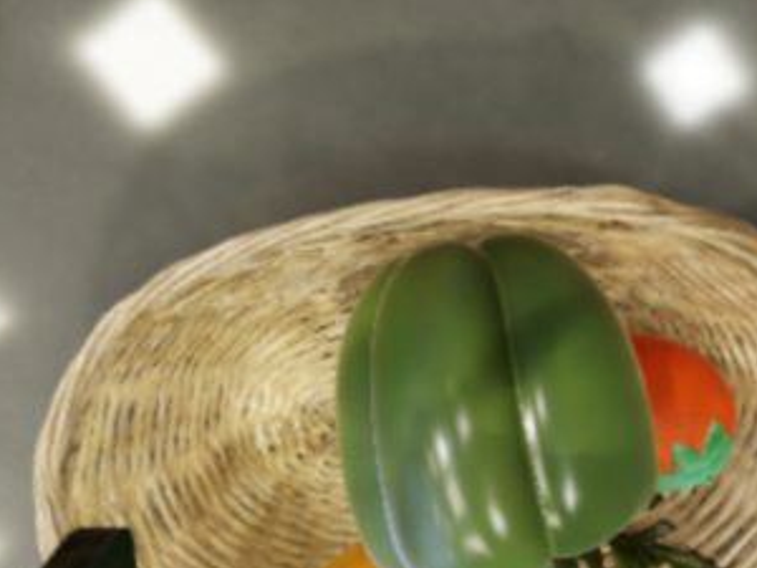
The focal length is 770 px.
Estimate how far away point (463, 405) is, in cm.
16.8
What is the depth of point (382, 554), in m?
0.185
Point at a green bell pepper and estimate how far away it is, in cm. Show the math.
Pixel: (518, 379)
Edges: (338, 442), (645, 387)
Apparent span = sqrt((645 - 338)**2 + (442 - 387)**2) = 312 px
Actual span ~ 7.7 cm
Depth = focal length * actual span / apparent span = 770 * 7.7 / 312 = 19.0 cm
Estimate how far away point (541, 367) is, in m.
0.174
